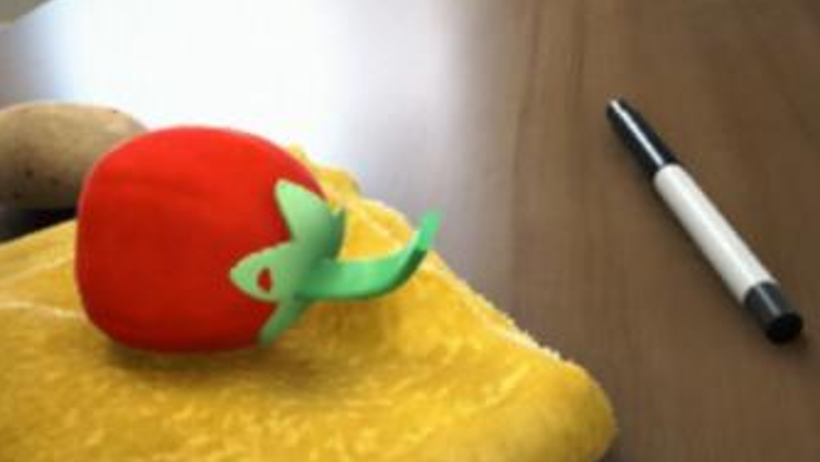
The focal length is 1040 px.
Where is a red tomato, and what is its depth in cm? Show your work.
Position in the image: (232, 256)
Edges: (256, 135), (256, 343)
Size in the image = 343 - 135 = 208 px
True size: about 4.3 cm
Depth = focal length * true size / size in the image = 1040 * 4.3 / 208 = 21.5 cm
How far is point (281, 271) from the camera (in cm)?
20.5
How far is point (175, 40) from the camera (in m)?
0.509
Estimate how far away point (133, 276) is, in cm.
19.8
